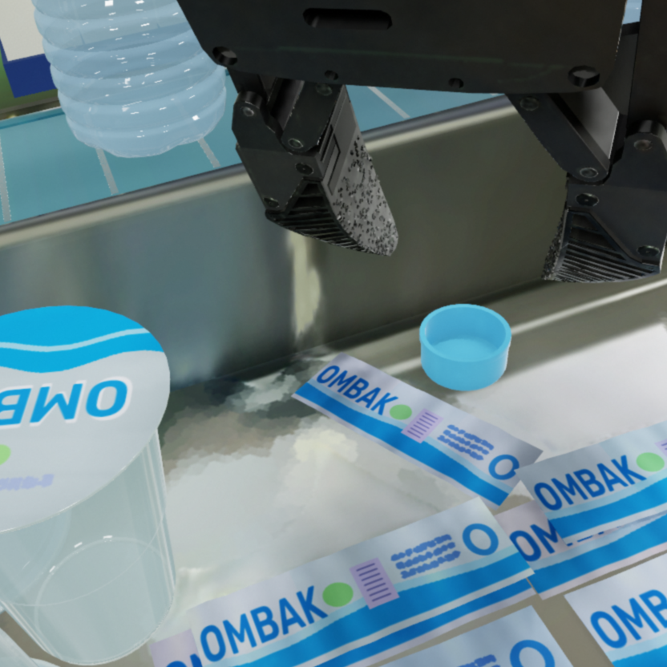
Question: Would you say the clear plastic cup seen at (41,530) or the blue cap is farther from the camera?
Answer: blue cap

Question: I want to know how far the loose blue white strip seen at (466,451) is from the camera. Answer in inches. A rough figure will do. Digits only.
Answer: 11

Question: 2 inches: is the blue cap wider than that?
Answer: no

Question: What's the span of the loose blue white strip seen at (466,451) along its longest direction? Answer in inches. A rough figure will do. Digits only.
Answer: 3

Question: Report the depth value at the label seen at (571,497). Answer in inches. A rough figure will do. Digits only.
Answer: 10

